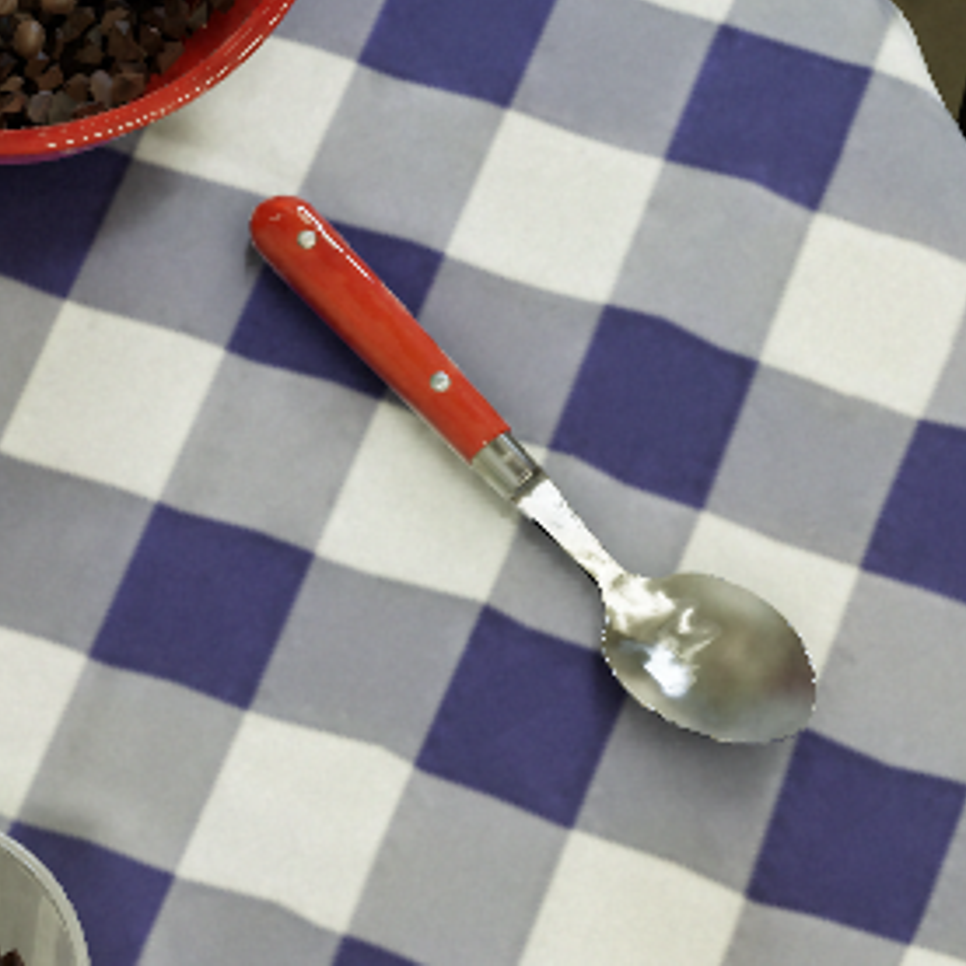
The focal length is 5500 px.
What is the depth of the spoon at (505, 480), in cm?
140.3
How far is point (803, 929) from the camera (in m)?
1.288
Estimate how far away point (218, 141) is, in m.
1.383
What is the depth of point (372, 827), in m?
1.295
